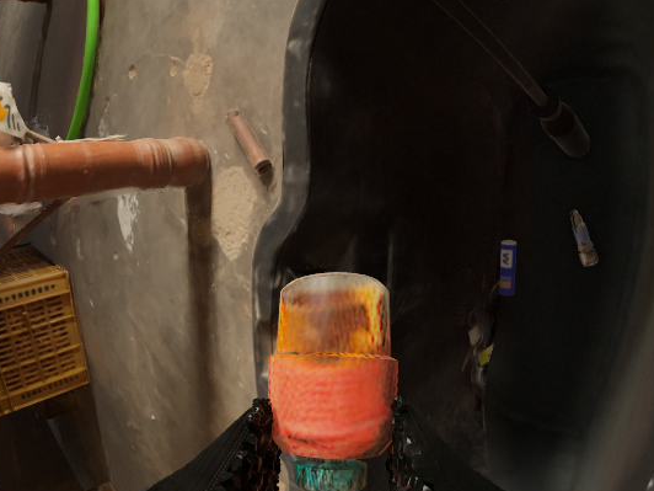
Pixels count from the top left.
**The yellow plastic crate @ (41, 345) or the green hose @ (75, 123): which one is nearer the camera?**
green hose

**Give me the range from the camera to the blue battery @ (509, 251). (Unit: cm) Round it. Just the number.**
38

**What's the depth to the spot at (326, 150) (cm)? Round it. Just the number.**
17

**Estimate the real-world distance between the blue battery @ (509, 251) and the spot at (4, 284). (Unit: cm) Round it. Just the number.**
133

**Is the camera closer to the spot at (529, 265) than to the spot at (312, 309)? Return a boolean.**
False

